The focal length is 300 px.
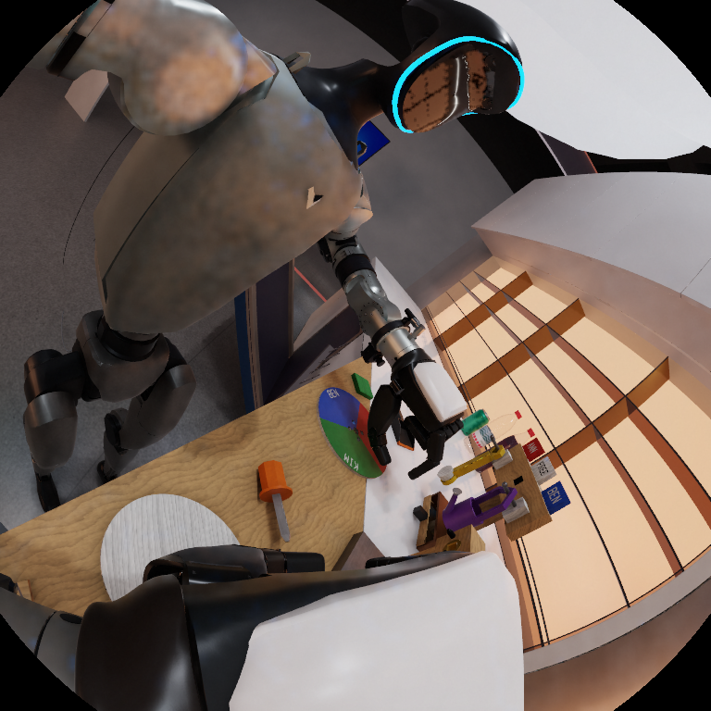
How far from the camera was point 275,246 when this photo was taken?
0.812 feet

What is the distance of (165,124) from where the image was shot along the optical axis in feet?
0.329

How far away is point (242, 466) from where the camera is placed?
26.7cm

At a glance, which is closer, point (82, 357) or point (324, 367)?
point (82, 357)

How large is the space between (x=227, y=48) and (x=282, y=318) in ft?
4.895

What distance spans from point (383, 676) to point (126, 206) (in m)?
0.289

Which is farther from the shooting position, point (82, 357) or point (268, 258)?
point (82, 357)

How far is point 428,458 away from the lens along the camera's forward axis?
37.1cm

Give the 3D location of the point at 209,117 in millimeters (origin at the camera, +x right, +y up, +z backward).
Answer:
(-80, 131, -116)

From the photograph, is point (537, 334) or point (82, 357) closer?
point (82, 357)

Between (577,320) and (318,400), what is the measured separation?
55.14 inches

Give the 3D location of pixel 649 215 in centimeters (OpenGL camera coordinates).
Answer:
(107.0, 51.1, -64.0)

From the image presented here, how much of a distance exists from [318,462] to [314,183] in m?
0.308

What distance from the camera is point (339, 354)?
42.15 inches

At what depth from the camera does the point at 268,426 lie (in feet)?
1.086

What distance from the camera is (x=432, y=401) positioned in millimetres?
367

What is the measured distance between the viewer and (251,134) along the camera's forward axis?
0.461ft
